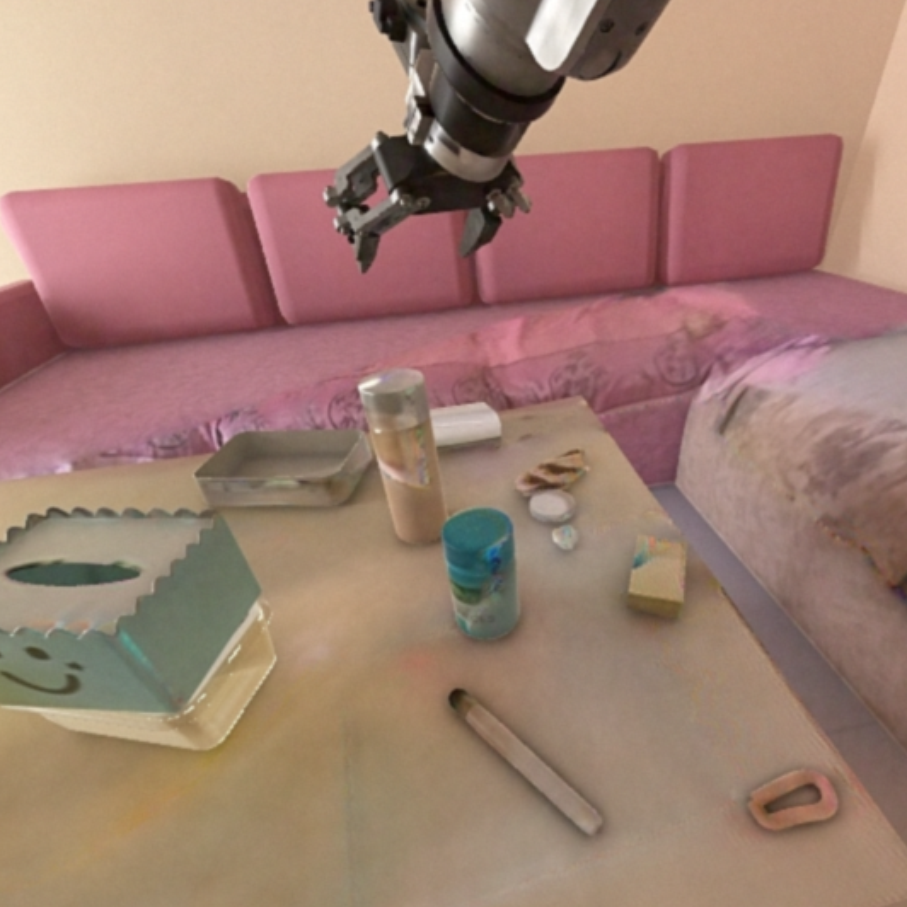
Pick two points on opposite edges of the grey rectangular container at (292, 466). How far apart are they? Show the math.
Physical size ~ 22.9 cm
Opposite edges: (196, 469), (366, 465)
Apparent size = sqrt((366 - 196)**2 + (469 - 465)**2) = 170 px
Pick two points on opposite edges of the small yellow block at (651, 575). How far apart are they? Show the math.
Physical size ~ 4.9 cm
Opposite edges: (632, 572), (683, 581)
Apparent size = sqrt((683 - 632)**2 + (581 - 572)**2) = 52 px
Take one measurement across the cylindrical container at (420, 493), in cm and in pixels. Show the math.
Physical size ~ 6.4 cm
Opposite edges: (385, 486), (441, 475)
Apparent size = sqrt((441 - 385)**2 + (486 - 475)**2) = 57 px
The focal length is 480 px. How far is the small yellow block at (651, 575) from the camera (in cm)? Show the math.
Depth = focal length * physical size / apparent size = 480 * 4.9 / 52 = 45.2 cm
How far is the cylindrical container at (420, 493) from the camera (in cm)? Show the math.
Depth = focal length * physical size / apparent size = 480 * 6.4 / 57 = 53.9 cm
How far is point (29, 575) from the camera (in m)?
0.384
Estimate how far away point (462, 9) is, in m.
0.199
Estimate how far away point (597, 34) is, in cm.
17.3
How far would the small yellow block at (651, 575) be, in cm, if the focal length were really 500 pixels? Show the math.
Depth = focal length * physical size / apparent size = 500 * 4.9 / 52 = 47.1 cm
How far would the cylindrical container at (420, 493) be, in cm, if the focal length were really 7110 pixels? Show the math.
Depth = focal length * physical size / apparent size = 7110 * 6.4 / 57 = 798.3 cm
